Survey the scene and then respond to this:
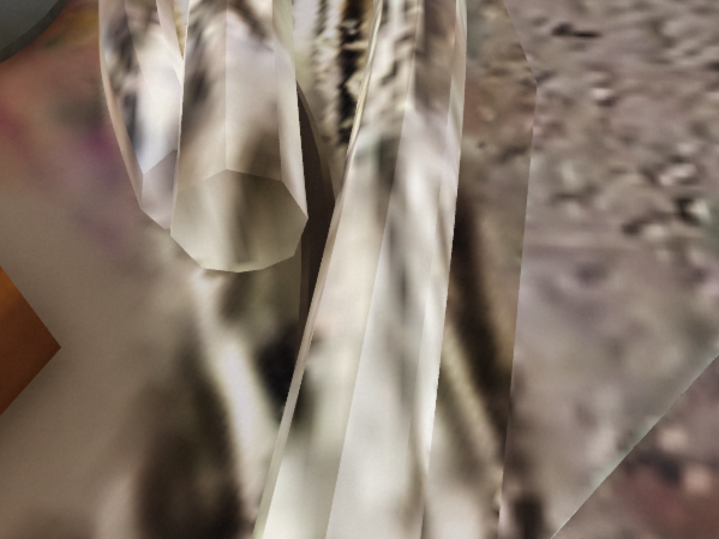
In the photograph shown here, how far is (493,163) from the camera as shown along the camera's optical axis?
0.471 feet

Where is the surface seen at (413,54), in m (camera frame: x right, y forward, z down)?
(0.010, 0.129, -0.040)

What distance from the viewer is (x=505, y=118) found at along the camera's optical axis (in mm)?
152

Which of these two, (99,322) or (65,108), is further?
(65,108)

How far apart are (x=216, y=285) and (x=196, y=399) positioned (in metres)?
0.02

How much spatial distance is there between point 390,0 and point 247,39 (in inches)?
1.32

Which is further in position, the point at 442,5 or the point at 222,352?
the point at 442,5

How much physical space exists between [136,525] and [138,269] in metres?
0.05

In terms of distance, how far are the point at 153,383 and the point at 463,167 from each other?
2.95 inches

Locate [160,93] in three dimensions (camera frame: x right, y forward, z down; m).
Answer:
(-0.038, 0.131, -0.034)

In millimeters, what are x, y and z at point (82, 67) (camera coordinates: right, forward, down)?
(-67, 165, -48)

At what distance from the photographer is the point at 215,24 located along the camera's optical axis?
13.0 centimetres

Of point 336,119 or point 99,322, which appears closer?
point 99,322

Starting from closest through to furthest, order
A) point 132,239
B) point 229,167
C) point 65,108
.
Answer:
1. point 229,167
2. point 132,239
3. point 65,108

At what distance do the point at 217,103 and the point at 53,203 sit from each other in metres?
0.05

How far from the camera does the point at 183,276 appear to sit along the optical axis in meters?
0.13

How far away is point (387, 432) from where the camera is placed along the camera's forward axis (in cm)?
8.8

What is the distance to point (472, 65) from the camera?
163 mm

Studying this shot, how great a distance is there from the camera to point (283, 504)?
0.08 metres

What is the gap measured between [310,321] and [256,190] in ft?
0.08

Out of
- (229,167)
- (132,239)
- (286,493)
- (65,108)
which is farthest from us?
(65,108)

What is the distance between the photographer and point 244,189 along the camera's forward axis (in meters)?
0.11

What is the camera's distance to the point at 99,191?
14.1 cm
